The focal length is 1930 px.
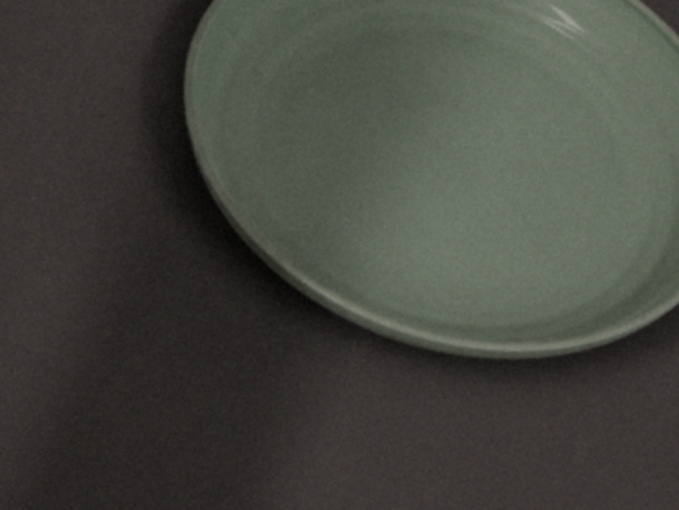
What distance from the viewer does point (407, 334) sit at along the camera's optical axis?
23.99 inches

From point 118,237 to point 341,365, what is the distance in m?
0.087

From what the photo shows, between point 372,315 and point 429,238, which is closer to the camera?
point 372,315

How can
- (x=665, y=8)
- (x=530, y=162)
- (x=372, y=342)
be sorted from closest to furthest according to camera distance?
(x=372, y=342), (x=530, y=162), (x=665, y=8)

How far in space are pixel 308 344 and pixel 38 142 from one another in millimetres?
120

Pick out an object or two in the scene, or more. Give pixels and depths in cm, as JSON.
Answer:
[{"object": "green plate", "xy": [580, 119], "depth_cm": 71.4}]

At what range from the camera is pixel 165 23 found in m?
0.713

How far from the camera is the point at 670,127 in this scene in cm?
71.1

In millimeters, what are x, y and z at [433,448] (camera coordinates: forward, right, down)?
(620, 30, 62)

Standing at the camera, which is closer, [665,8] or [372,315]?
[372,315]

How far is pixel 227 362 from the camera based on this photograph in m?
0.626

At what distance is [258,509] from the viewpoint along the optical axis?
595 mm

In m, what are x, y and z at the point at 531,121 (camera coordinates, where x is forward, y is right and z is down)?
(0.708, 0.071, -0.049)

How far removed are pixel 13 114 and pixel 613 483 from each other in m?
0.241

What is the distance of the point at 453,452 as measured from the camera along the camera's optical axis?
2.035ft

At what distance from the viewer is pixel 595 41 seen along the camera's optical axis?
0.732 m

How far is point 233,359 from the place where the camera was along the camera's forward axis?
0.627 meters
